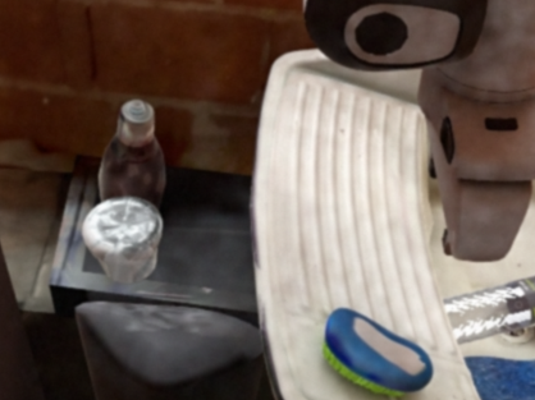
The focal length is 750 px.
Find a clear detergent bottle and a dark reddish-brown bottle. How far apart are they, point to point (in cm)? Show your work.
Clear detergent bottle: pixel (494, 302), depth ≈ 94.4 cm
Dark reddish-brown bottle: pixel (123, 162), depth ≈ 107.5 cm
Gap in the image plane ≈ 51.3 cm
Depth gap = 107.5 − 94.4 = 13.1 cm
Distance = √(gap in the image plane² + depth gap²) = √(51.3² + 13.1²) = 52.9 cm
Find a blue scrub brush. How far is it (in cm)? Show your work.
Location: (365, 357)
Edges: (325, 330), (426, 386)
Span in pixels = √((426 − 325)² + (386 − 330)²) = 115 px
Physical span ≈ 10.3 cm
Distance = focal length × physical span ÷ span in pixels = 750 × 10.3 ÷ 115 = 67.2 cm
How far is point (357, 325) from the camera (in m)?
0.692
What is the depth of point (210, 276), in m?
1.128
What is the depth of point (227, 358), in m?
1.048
